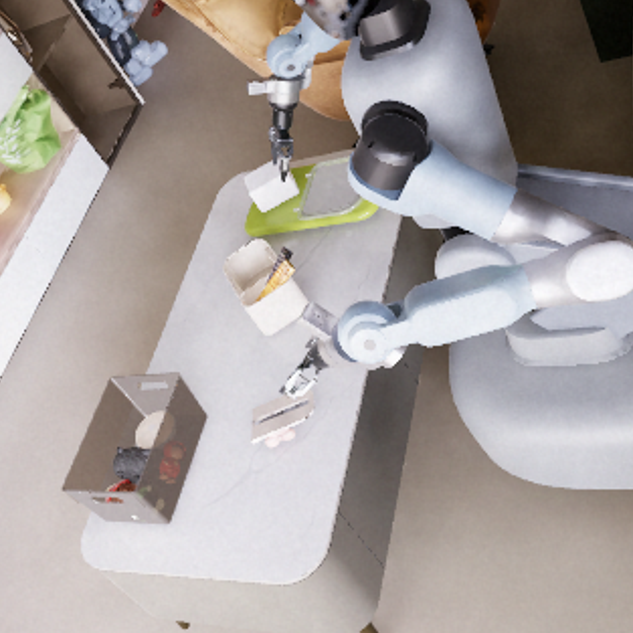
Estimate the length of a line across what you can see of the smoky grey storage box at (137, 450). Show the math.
Actual size: about 33.0 cm
Edges: (109, 521), (169, 372)
Apparent size = sqrt((169 - 109)^2 + (521 - 372)^2) = 161 px
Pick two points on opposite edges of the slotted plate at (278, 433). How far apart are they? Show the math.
Actual size: about 14.3 cm
Edges: (250, 432), (315, 405)
Apparent size = sqrt((315 - 250)^2 + (432 - 405)^2) = 70 px
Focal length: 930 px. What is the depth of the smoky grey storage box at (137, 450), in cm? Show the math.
Depth = focal length * actual size / apparent size = 930 * 33.0 / 161 = 190.6 cm
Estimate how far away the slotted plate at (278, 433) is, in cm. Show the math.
Depth = focal length * actual size / apparent size = 930 * 14.3 / 70 = 190.0 cm
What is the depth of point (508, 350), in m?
1.871
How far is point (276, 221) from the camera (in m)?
2.341
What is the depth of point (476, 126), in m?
1.499
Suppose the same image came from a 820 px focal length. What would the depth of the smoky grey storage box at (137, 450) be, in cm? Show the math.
Depth = focal length * actual size / apparent size = 820 * 33.0 / 161 = 168.1 cm
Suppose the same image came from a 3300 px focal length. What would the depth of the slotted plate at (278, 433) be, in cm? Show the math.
Depth = focal length * actual size / apparent size = 3300 * 14.3 / 70 = 674.1 cm
